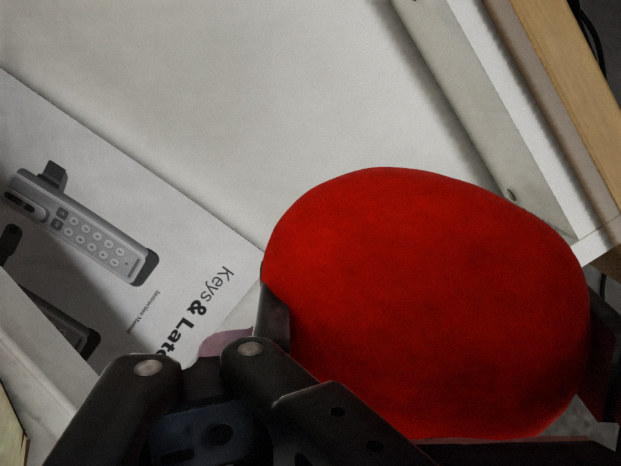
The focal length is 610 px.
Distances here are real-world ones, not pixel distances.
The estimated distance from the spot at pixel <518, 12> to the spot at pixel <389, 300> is 0.161 m.
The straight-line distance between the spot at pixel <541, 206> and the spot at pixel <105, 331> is 0.268 m.
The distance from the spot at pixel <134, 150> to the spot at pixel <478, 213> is 0.268 m.
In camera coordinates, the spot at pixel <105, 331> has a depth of 0.385 m.
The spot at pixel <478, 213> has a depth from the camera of 0.133 m.
